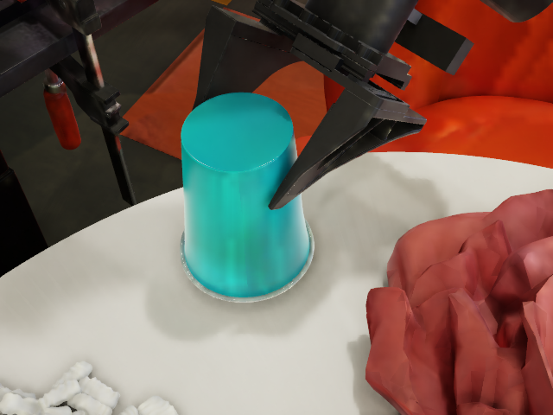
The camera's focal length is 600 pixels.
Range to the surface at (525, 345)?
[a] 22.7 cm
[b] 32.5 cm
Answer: [b] 32.5 cm
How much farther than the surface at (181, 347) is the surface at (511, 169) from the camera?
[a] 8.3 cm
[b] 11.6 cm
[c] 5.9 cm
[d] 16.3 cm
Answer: [b] 11.6 cm
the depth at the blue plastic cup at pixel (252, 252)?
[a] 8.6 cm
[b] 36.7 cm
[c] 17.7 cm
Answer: [b] 36.7 cm
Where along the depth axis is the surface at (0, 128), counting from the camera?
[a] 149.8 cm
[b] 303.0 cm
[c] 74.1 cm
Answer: [a] 149.8 cm
